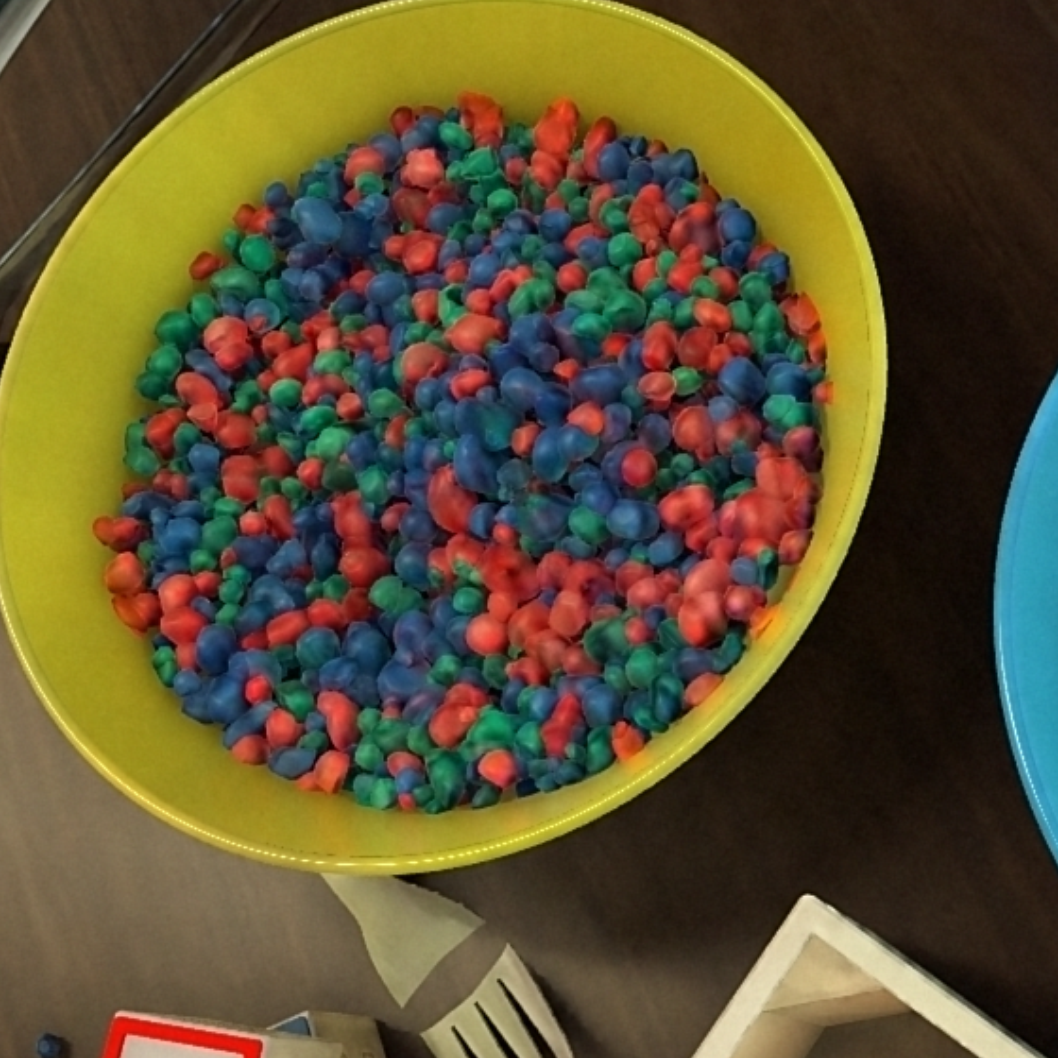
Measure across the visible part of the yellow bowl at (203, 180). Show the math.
Actual span ~ 17.6 cm
Edges: (96, 770), (774, 92)
Span in pixels = sqrt((774 - 96)**2 + (770 - 92)**2) = 959 px
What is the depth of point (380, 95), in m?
0.36
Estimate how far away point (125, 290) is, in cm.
35.9
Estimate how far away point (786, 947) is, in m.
0.28
